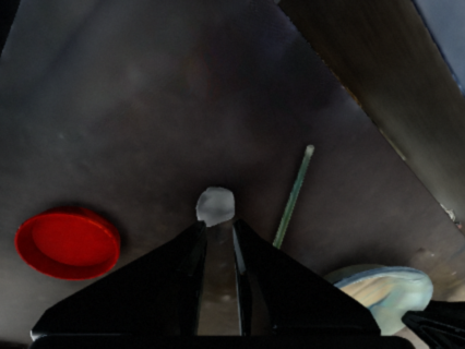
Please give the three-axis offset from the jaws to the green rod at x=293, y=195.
right 1.7 inches, up 0.6 inches, forward 0.7 inches
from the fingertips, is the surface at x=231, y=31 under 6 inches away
yes
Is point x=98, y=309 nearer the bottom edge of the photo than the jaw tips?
yes
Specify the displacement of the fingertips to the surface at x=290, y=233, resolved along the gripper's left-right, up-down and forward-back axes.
right 1.9 inches, down 0.8 inches, forward 1.0 inches
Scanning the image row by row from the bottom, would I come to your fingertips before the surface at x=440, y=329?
no
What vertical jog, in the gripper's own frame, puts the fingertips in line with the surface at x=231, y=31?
up 3.9 inches
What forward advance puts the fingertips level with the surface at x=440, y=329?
0.5 inches
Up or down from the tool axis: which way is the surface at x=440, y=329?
down
